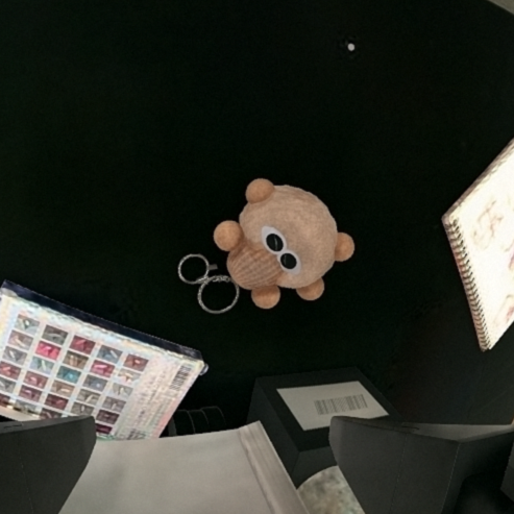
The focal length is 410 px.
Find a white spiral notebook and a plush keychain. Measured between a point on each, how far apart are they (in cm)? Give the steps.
White spiral notebook: pixel (509, 213), depth ≈ 33.9 cm
Plush keychain: pixel (294, 234), depth ≈ 23.2 cm
Offset across the image ≈ 24.9 cm
Depth offset = 33.9 - 23.2 = 10.7 cm
Total distance = sqrt(offset across the image^2 + depth offset^2) = sqrt(24.9^2 + 10.7^2) = 27.1 cm
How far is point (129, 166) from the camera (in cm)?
24.2
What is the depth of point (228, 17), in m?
0.224
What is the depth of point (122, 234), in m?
0.255
